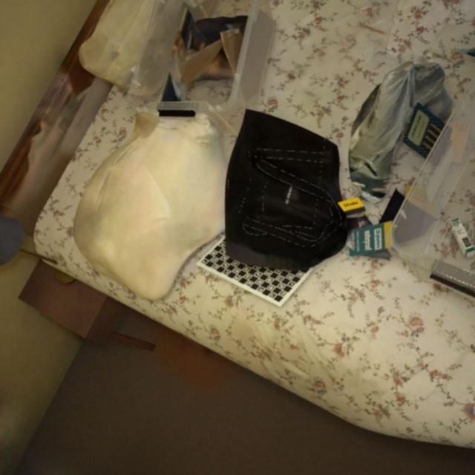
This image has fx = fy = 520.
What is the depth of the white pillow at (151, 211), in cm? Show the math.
Real size ≈ 59.2 cm
Edges: (107, 276), (214, 122)
Apparent size = √((214 − 107)² + (276 − 122)²) = 188 px
Distance from the camera = focal length × real size / apparent size = 520 × 59.2 / 188 = 163.7 cm
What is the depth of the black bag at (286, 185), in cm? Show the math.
Real size ≈ 44.8 cm
Edges: (286, 121), (286, 269)
Apparent size = 269 − 121 = 148 px
Distance from the camera = focal length × real size / apparent size = 520 × 44.8 / 148 = 157.4 cm
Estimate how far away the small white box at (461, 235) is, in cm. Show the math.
Real size ≈ 11.0 cm
Edges: (453, 219), (472, 256)
Apparent size = √((472 − 453)² + (256 − 219)²) = 42 px
Distance from the camera = focal length × real size / apparent size = 520 × 11.0 / 42 = 136.2 cm
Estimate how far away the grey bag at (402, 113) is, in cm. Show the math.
Real size ≈ 38.6 cm
Edges: (350, 177), (441, 67)
Apparent size = √((441 − 350)² + (177 − 67)²) = 143 px
Distance from the camera = focal length × real size / apparent size = 520 × 38.6 / 143 = 140.4 cm
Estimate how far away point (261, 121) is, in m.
1.524
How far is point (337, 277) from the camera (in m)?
1.520
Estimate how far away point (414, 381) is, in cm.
135.8
